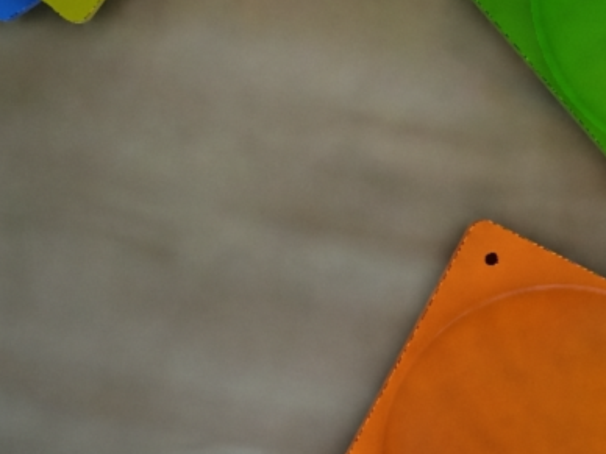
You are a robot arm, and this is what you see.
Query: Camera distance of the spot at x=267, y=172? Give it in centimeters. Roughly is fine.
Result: about 31 cm
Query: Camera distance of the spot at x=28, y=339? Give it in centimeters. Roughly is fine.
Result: about 32 cm
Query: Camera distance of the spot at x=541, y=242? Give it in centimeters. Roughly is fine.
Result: about 32 cm
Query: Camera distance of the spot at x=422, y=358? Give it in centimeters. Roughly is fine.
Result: about 31 cm
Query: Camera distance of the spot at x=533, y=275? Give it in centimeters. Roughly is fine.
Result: about 31 cm
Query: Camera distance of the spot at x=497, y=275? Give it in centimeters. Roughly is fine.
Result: about 31 cm
